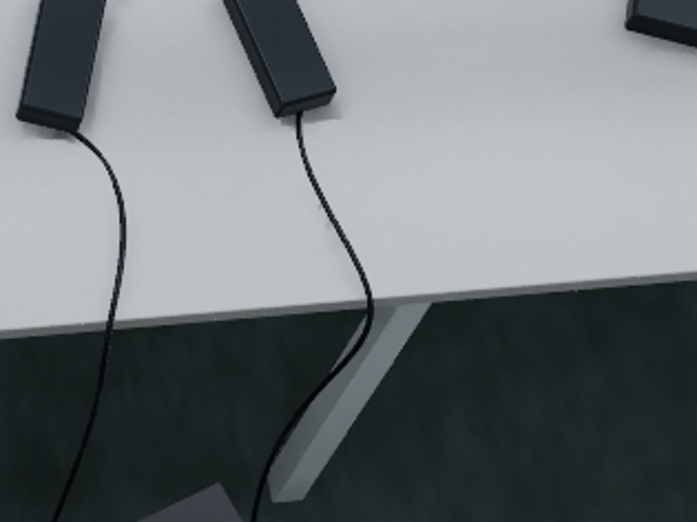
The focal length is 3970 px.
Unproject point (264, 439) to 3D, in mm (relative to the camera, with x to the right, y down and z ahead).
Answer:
(-103, 219, 4877)

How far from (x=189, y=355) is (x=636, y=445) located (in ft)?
1.90

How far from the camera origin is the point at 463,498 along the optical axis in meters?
4.91

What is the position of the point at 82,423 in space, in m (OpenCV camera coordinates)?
(-0.323, 0.198, 4.824)

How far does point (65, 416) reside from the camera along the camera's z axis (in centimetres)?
482.2

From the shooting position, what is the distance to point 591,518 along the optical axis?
4944 mm

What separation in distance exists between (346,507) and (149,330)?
0.33 metres

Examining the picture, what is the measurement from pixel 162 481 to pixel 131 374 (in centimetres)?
14.3

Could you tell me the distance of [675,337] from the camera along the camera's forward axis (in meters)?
5.08

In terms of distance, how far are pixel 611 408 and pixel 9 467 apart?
781 millimetres

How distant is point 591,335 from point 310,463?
498 mm

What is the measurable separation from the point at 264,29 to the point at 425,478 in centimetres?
86.3

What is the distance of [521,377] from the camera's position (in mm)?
5003

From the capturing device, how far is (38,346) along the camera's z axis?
15.922 ft

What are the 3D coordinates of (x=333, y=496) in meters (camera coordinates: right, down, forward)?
(-0.019, 0.289, 4.868)

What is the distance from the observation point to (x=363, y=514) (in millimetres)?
4868

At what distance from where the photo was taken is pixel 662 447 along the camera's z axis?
5011 mm

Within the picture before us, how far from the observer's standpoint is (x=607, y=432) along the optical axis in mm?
5001
